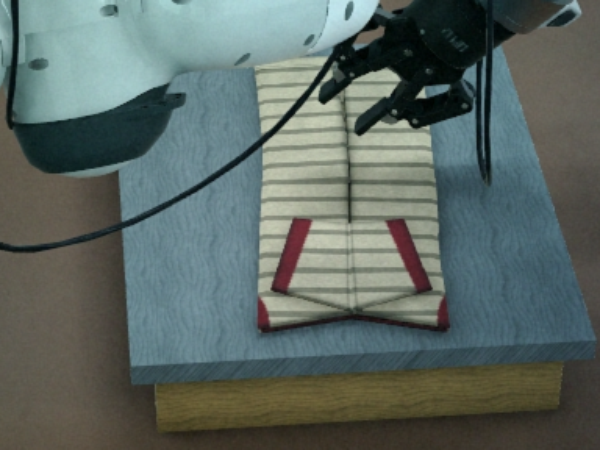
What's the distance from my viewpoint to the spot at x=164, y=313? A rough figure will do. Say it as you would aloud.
one hundred eighty centimetres
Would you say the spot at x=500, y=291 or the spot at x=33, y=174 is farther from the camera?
the spot at x=33, y=174
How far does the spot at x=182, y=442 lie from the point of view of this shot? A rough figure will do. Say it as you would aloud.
one hundred eighty-one centimetres
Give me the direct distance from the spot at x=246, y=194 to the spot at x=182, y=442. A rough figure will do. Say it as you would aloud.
twenty-five centimetres
